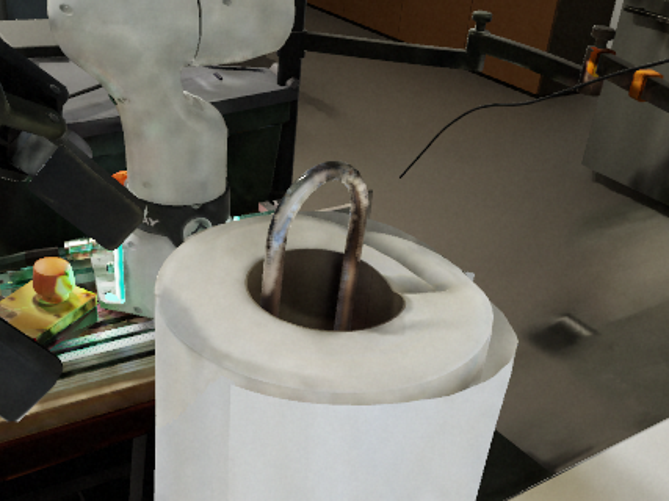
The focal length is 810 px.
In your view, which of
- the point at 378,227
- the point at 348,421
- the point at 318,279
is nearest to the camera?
the point at 348,421

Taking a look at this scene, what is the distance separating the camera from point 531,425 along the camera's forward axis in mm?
2040

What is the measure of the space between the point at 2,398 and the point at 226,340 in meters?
0.059

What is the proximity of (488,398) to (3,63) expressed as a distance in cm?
19.6

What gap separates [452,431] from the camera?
201 millimetres

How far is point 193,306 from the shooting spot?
210 millimetres

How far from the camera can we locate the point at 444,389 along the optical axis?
0.196 m

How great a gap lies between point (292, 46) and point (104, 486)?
0.910 m

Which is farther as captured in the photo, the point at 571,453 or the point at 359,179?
the point at 571,453

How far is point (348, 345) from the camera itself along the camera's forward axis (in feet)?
0.658

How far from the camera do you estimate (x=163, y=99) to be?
31.67 inches

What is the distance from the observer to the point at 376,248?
0.852 feet

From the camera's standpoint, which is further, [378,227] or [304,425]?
[378,227]

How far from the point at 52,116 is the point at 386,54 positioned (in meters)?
0.964

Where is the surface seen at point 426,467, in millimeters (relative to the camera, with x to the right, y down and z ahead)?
(23, 55, 204)

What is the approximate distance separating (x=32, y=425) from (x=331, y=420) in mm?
732

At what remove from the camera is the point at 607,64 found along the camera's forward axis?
982 mm

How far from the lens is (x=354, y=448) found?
19.1cm

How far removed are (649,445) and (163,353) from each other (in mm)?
571

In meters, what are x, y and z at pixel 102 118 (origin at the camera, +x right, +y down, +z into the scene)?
(-0.295, -0.168, 1.026)

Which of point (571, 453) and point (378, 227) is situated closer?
point (378, 227)

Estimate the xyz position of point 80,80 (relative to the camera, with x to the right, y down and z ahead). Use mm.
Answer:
(-364, -244, 1158)

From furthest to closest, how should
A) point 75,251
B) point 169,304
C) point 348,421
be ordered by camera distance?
point 75,251
point 169,304
point 348,421
